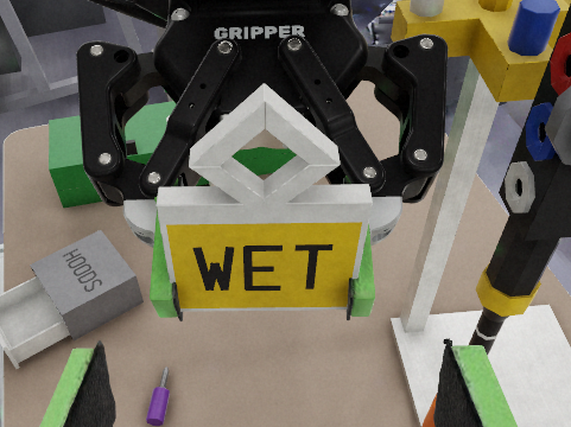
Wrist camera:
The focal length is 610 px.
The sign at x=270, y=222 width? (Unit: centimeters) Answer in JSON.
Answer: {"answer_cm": 6.2}
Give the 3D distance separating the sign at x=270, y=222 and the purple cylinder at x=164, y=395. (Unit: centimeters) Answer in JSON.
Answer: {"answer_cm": 44.0}
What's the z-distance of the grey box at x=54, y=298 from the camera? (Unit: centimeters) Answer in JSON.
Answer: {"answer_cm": 62.7}
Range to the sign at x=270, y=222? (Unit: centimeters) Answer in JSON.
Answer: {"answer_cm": 17.9}
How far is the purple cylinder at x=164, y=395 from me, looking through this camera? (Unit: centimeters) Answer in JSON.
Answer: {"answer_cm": 58.8}
